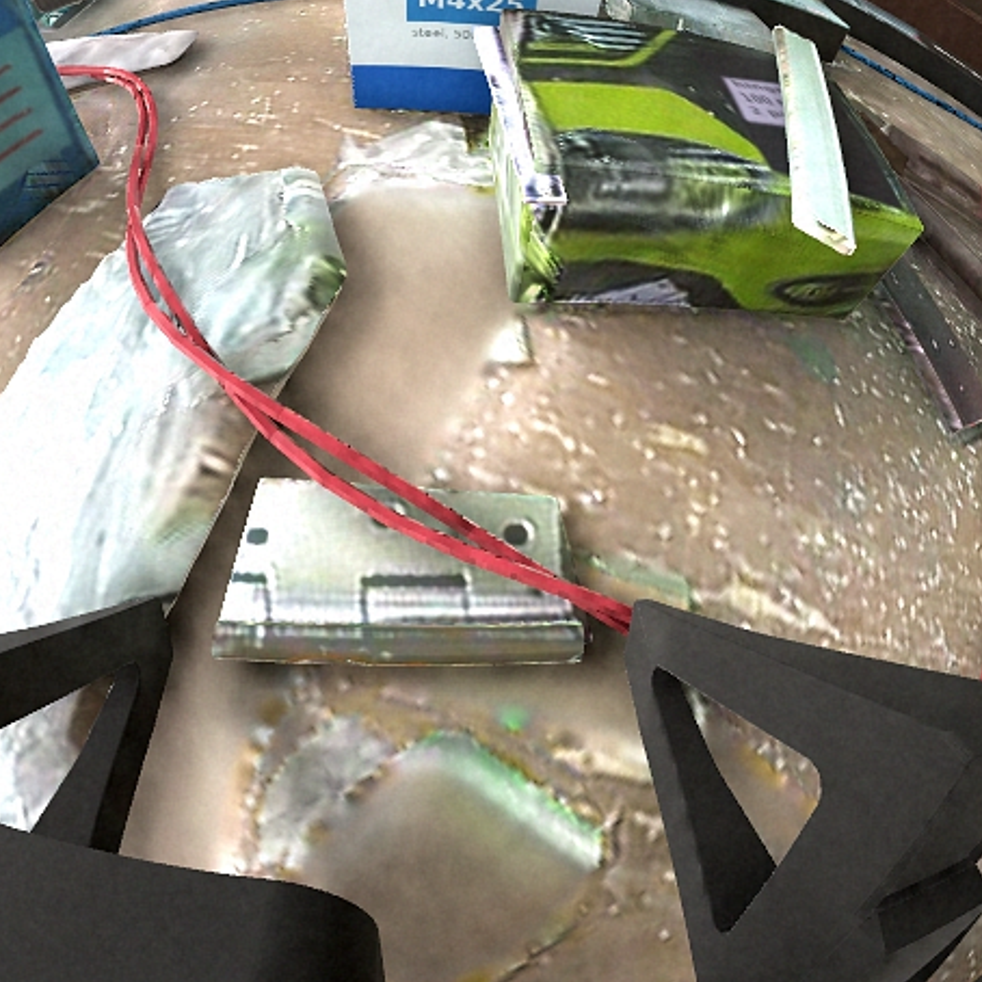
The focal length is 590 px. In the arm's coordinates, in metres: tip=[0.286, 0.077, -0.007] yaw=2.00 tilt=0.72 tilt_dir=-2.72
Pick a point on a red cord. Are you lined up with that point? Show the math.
Red cord: pixel (191, 347)
Going straight down, the gripper lands at: (395, 636)
Error right in the picture ~ -0.044 m
Error up in the picture ~ 0.058 m
Picture right, in the arm's axes = (cos(yaw), sin(yaw)) = (cos(2.00), sin(2.00)) = (-0.416, 0.909)
Picture up, in the arm's axes = (-sin(yaw), cos(yaw)) = (-0.909, -0.416)
Move = error right * picture right + error up * picture up = -0.044 * (-0.416, 0.909) + 0.058 * (-0.909, -0.416) = (-0.034, -0.064) m
New position = tip + move = (0.286, 0.077) + (-0.034, -0.064) = (0.252, 0.013) m
Length of the move = sqrt((-0.034)**2 + (-0.064)**2) = 0.072 m
Lined up (within 0.02 m)? 0.072 >= 0.02, so no
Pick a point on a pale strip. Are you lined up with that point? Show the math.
Pale strip: pixel (823, 187)
Going straight down, the gripper lands at: (395, 636)
Error right in the picture ~ 0.099 m
Error up in the picture ~ 0.089 m
Picture right, in the arm's axes = (cos(yaw), sin(yaw)) = (cos(2.00), sin(2.00)) = (-0.416, 0.909)
Picture up, in the arm's axes = (-sin(yaw), cos(yaw)) = (-0.909, -0.416)
Move = error right * picture right + error up * picture up = 0.099 * (-0.416, 0.909) + 0.089 * (-0.909, -0.416) = (-0.122, 0.053) m
New position = tip + move = (0.286, 0.077) + (-0.122, 0.053) = (0.164, 0.130) m
Length of the move = sqrt((-0.122)**2 + 0.053**2) = 0.133 m
Lined up (within 0.02 m)? 0.133 >= 0.02, so no
